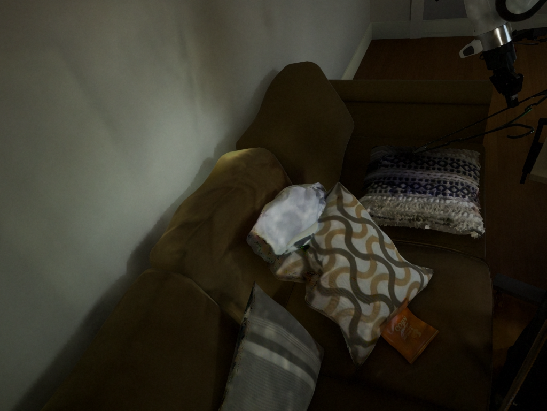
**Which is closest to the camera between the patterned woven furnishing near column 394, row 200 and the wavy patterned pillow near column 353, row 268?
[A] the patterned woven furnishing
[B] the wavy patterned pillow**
[B] the wavy patterned pillow

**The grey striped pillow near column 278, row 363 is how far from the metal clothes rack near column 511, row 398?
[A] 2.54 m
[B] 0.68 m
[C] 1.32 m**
[B] 0.68 m

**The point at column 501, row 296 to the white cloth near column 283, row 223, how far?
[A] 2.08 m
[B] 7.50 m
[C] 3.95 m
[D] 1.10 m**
[D] 1.10 m

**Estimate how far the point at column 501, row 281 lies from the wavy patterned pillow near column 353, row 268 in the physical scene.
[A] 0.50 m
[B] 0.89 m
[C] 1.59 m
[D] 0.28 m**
[B] 0.89 m

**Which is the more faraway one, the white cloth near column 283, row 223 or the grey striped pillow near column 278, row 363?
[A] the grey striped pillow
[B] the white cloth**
[B] the white cloth

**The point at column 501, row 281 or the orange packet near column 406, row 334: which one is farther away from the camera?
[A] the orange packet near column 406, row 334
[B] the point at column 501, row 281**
[B] the point at column 501, row 281

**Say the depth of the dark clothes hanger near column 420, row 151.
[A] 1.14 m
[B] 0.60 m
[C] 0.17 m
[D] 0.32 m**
[A] 1.14 m

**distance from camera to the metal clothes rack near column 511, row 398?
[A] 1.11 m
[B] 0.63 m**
[A] 1.11 m

